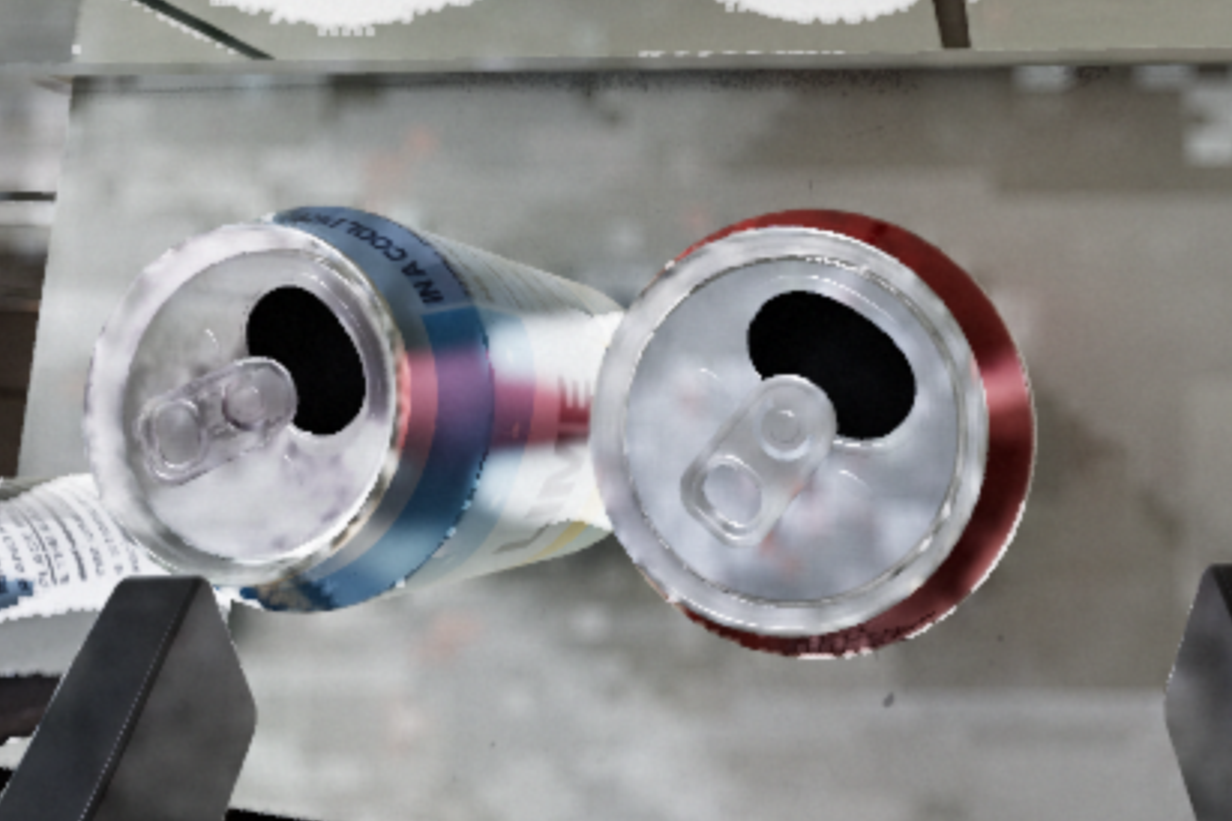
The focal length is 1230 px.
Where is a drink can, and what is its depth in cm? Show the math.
Pixel: (307, 450)
Edge pixels: (340, 607), (362, 210)
Span in pixels = sqrt((362 - 340)^2 + (607 - 210)^2) = 398 px
Real span: about 6.2 cm
Depth = focal length * real span / span in pixels = 1230 * 6.2 / 398 = 19.2 cm
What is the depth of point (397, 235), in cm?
19.7
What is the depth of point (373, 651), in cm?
30.3
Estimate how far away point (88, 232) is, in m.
0.338
